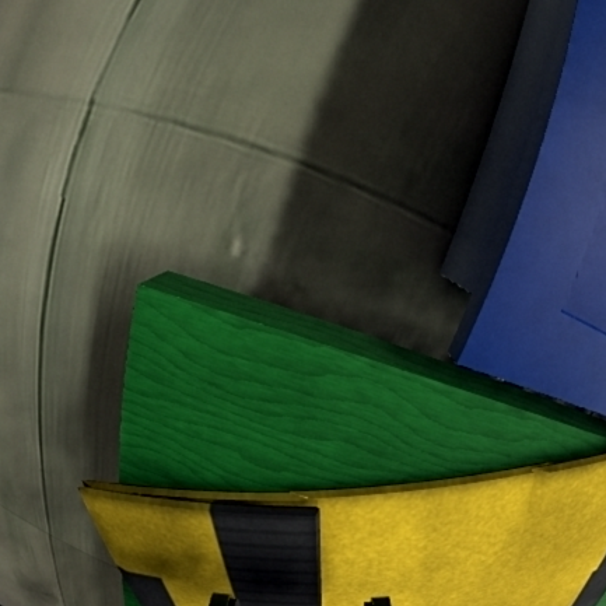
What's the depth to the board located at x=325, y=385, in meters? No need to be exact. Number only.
0.09
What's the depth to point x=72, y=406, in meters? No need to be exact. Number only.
0.19
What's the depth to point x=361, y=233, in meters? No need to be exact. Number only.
0.16
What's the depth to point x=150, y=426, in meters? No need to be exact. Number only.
0.10
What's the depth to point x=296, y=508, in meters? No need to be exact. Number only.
0.10
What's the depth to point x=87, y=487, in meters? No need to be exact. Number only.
0.10
